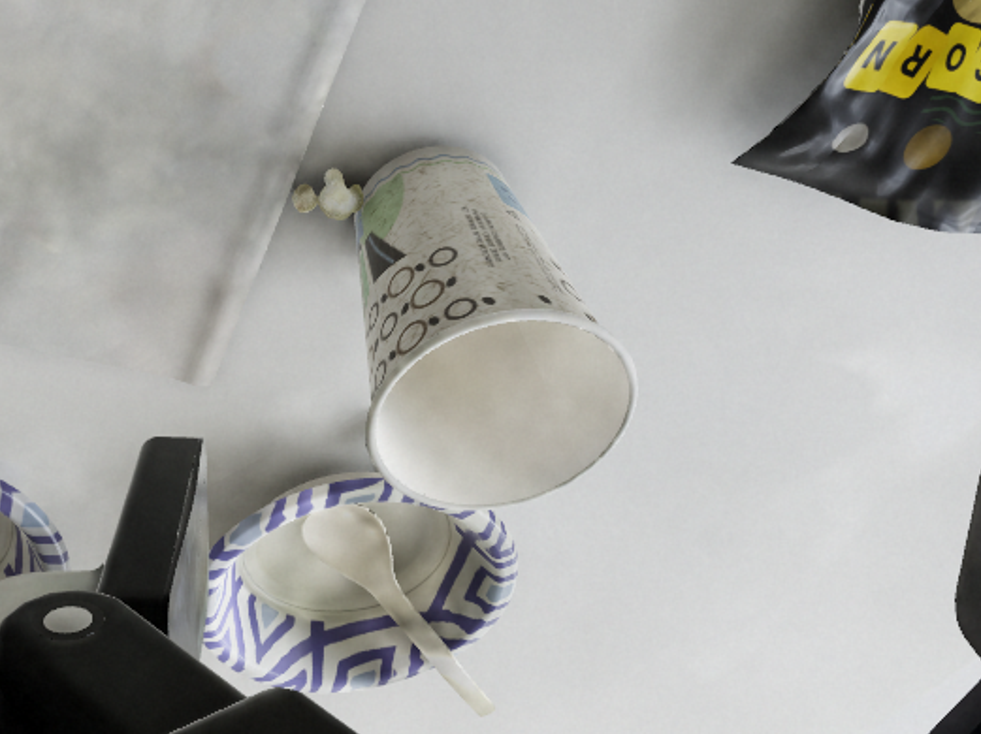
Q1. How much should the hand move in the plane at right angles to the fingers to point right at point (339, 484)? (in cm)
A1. left 2.3 and down 18.9

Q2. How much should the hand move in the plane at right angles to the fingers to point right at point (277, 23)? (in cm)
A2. left 4.6 and up 0.7

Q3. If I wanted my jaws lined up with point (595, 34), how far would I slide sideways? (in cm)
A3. right 6.5

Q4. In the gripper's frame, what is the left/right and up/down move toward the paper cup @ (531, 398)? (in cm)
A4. right 4.5 and down 12.3

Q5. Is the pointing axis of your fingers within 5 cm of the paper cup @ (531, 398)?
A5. no

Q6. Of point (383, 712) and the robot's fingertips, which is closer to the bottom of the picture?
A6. point (383, 712)

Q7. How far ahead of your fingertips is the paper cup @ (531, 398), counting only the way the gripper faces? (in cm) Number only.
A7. 31.0

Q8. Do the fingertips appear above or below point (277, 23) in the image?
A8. below

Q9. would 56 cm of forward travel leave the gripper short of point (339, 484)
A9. no

